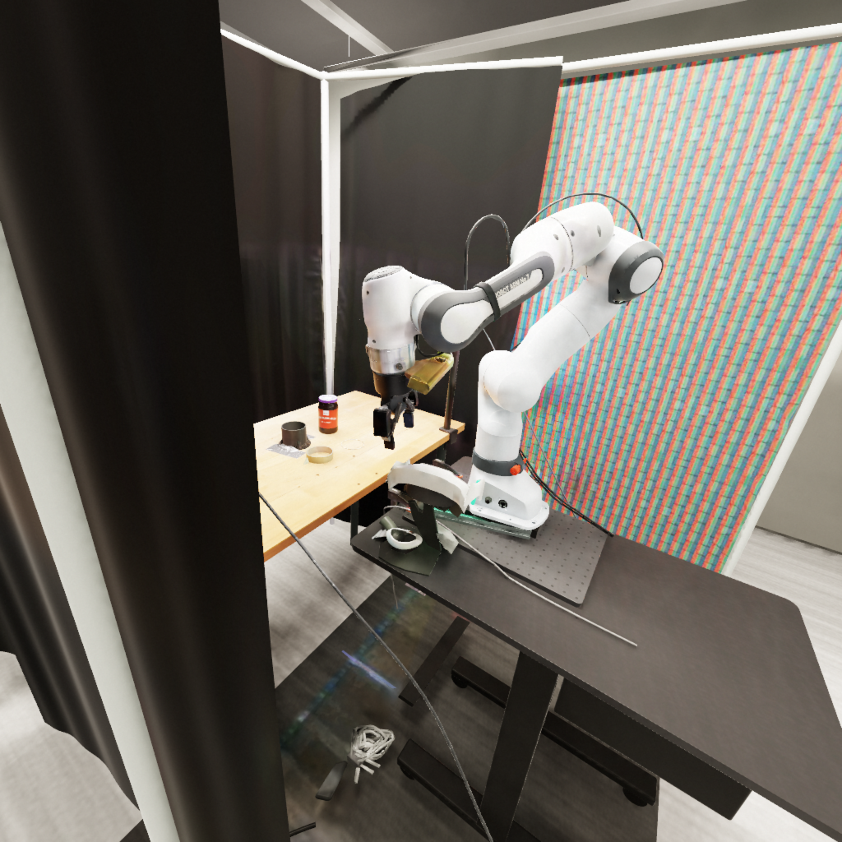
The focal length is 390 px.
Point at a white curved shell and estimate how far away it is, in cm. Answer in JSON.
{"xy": [429, 491], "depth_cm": 84.8}
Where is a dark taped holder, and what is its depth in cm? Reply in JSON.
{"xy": [289, 447], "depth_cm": 129.2}
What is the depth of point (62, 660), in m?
1.023
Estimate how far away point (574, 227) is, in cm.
69.1
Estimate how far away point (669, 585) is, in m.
0.880
